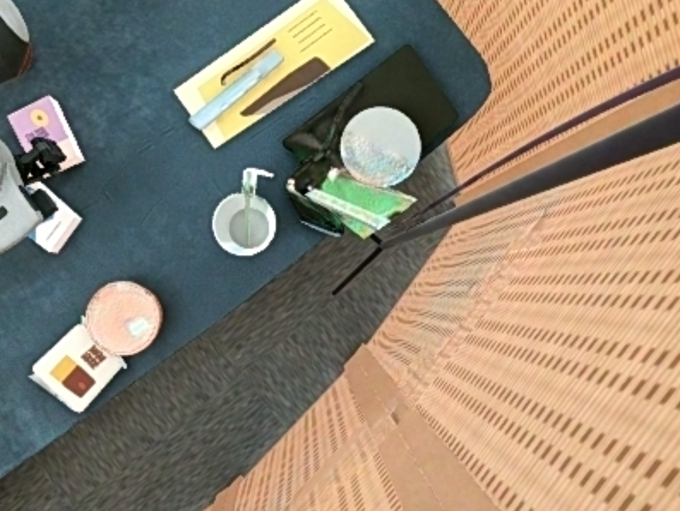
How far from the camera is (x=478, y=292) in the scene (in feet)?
3.670

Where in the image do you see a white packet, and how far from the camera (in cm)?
(77,367), 106.8 cm

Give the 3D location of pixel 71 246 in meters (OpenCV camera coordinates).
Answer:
(-0.362, -0.013, 1.095)

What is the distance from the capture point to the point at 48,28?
110.4 cm

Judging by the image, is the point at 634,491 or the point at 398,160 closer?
the point at 634,491

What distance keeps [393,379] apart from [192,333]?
1.051ft

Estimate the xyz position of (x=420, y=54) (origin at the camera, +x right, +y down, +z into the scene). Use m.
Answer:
(0.106, -0.268, 1.133)

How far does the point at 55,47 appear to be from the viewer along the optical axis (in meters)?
1.104

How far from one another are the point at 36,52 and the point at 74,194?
0.199 metres

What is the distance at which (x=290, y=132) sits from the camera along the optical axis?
111.8 centimetres

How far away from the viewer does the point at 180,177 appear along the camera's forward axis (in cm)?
110.7

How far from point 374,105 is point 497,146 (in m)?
0.438

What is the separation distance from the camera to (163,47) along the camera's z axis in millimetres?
1113

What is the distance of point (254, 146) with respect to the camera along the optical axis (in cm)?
111.5

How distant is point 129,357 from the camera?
1.094 metres

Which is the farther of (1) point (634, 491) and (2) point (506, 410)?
(2) point (506, 410)

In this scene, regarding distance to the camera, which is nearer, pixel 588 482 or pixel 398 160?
pixel 588 482

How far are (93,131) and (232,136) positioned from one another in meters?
0.188
